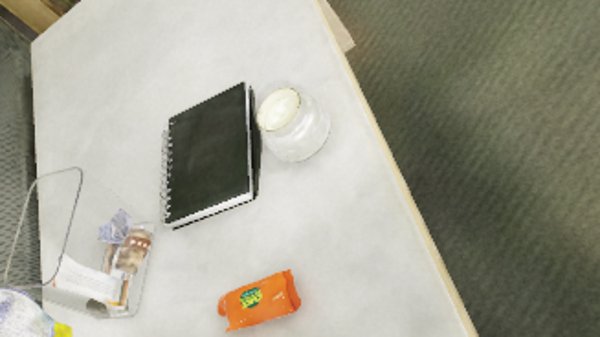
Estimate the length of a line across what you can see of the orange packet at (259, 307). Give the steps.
Physical size ≈ 4.8 cm
Edge pixels: (251, 282), (264, 322)
Apparent size = √((264 - 251)² + (322 - 282)²) = 42 px
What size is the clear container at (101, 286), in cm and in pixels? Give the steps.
Physical size ≈ 17.7 cm
Edge pixels: (18, 222), (150, 261)
Apparent size = √((150 - 18)² + (261 - 222)²) = 138 px
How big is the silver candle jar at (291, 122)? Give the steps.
Physical size ≈ 9.1 cm
Edge pixels: (266, 98), (319, 150)
Apparent size = √((319 - 266)² + (150 - 98)²) = 74 px
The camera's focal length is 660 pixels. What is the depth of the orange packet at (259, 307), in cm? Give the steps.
Depth = focal length × physical size / apparent size = 660 × 4.8 / 42 = 75.4 cm
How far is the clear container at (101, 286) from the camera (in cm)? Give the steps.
Depth = focal length × physical size / apparent size = 660 × 17.7 / 138 = 84.7 cm
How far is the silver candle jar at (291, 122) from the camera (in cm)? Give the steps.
Depth = focal length × physical size / apparent size = 660 × 9.1 / 74 = 81.2 cm
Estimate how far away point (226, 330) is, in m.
0.76
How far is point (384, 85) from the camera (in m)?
1.36
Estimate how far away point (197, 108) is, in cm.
93.7
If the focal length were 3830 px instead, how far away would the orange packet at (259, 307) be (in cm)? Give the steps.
Depth = focal length × physical size / apparent size = 3830 × 4.8 / 42 = 437.7 cm
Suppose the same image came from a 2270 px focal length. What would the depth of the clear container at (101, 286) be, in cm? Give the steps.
Depth = focal length × physical size / apparent size = 2270 × 17.7 / 138 = 291.2 cm
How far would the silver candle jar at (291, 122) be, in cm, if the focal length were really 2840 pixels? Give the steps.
Depth = focal length × physical size / apparent size = 2840 × 9.1 / 74 = 349.2 cm
